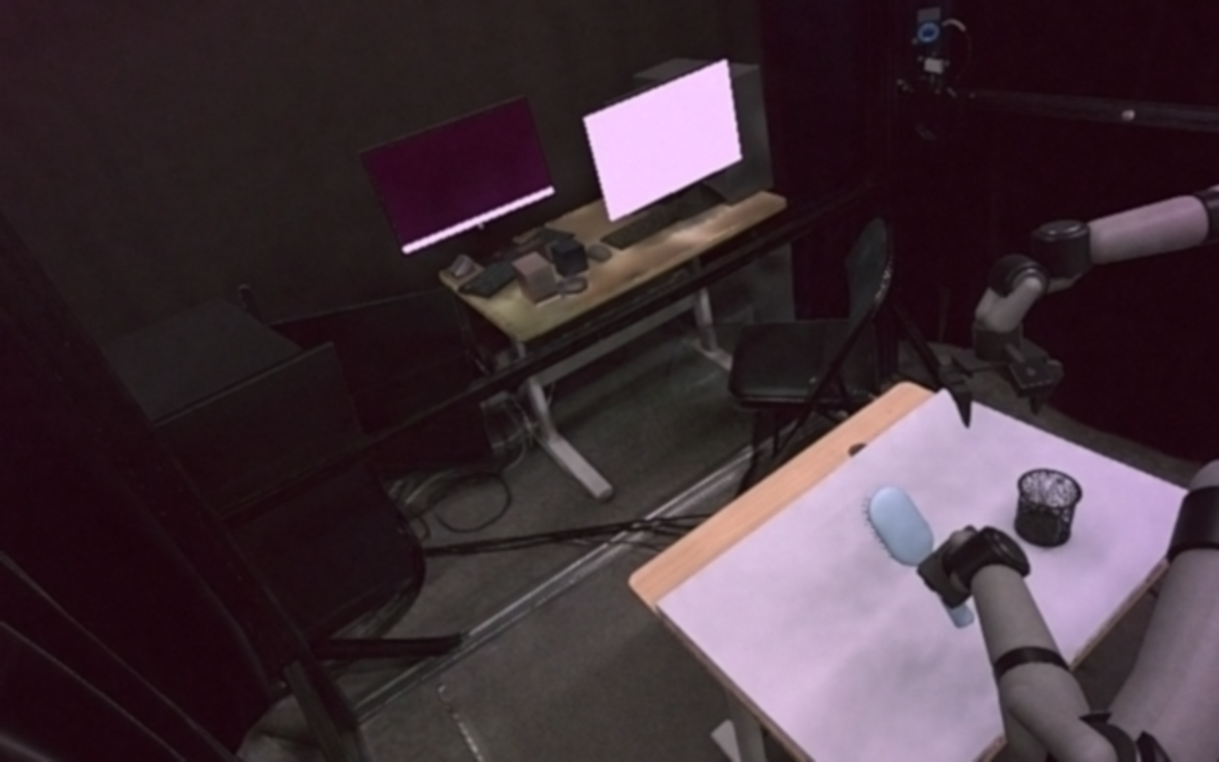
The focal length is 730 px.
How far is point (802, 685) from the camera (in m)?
1.112
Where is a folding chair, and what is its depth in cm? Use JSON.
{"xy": [784, 354], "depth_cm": 216.2}
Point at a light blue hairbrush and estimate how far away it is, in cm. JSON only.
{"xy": [889, 502], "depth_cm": 104.1}
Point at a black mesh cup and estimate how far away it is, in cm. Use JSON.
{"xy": [1054, 531], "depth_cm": 118.8}
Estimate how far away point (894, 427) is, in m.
1.514
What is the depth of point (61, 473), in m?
1.423
